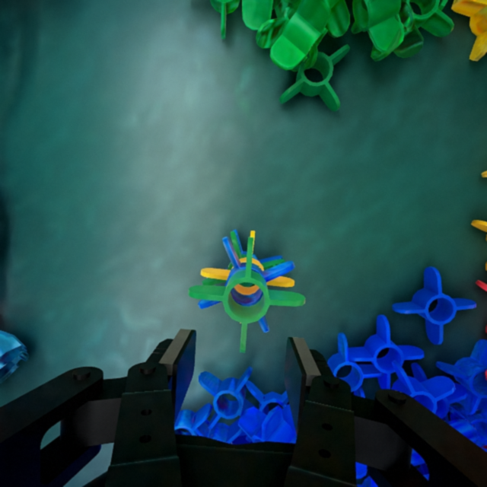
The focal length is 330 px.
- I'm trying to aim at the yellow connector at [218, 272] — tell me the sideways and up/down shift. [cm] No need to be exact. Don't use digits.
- One centimetre left; three centimetres up
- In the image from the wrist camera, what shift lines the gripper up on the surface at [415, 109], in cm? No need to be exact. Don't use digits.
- Twelve centimetres right; fourteen centimetres up
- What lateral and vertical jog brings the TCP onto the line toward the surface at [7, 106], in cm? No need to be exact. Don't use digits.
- Seventeen centimetres left; fourteen centimetres up
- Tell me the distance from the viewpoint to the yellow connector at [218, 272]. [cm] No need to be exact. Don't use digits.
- Twenty centimetres
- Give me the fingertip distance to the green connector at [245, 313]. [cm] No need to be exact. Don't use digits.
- Two centimetres
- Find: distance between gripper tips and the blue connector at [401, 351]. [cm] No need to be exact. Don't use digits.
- Fourteen centimetres
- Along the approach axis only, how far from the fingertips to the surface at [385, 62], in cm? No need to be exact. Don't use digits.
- Eleven centimetres
